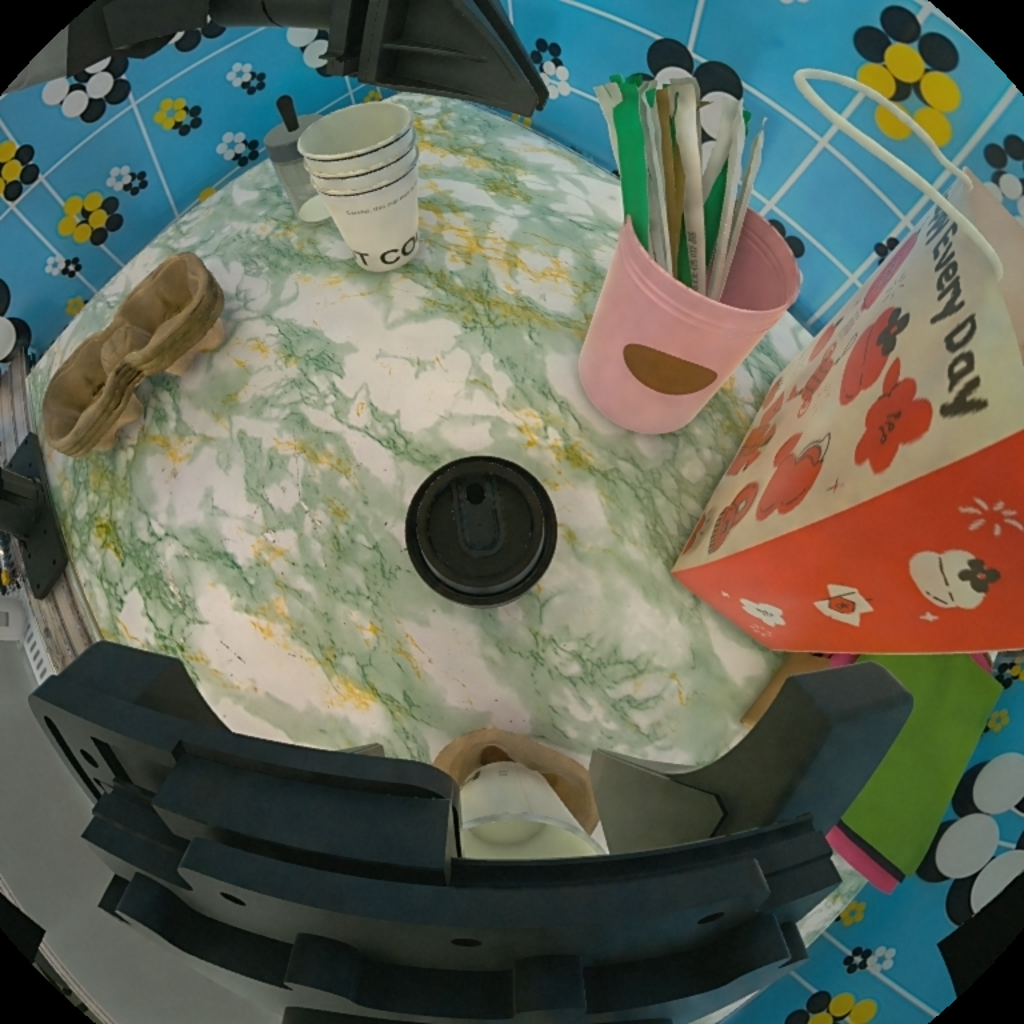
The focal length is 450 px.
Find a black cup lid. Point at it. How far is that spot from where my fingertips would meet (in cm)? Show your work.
Where the fingertips would meet: pixel (487, 759), depth ~ 14.4 cm
Black cup lid: pixel (462, 538), depth ~ 24.8 cm
Forward = object depth - fingertip depth = 24.8 - 14.4 = 10.4 cm
Right of the fingertips ~ -1.9 cm
Down from the fingertips ~ -7.3 cm
Straight-line distance = sqrt(forward**2 + right**2 + down**2) = sqrt(10.4**2 + (-1.9)**2 + (-7.3)**2) = 12.8 cm
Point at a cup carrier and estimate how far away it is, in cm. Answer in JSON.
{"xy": [150, 324], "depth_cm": 31.1}
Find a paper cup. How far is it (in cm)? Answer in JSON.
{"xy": [370, 139], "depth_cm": 27.5}
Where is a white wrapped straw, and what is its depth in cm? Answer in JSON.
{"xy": [716, 271], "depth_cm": 23.3}
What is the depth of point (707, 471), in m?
0.330
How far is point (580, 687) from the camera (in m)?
0.291
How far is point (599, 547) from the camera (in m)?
0.314
